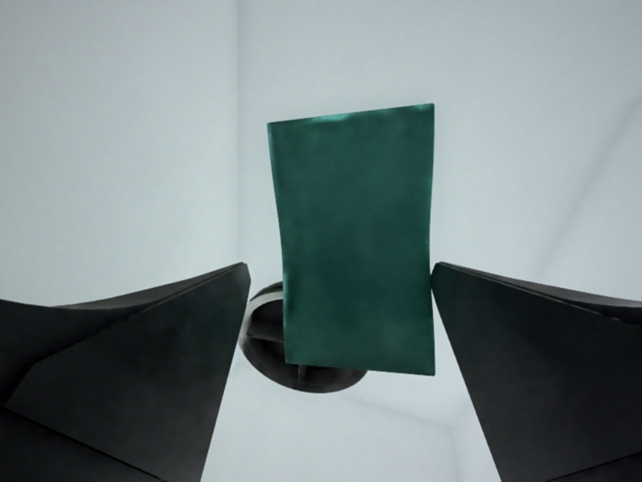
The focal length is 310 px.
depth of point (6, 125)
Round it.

6 cm.

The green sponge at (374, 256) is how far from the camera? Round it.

13 cm.

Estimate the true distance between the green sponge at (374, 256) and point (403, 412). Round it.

15 cm.

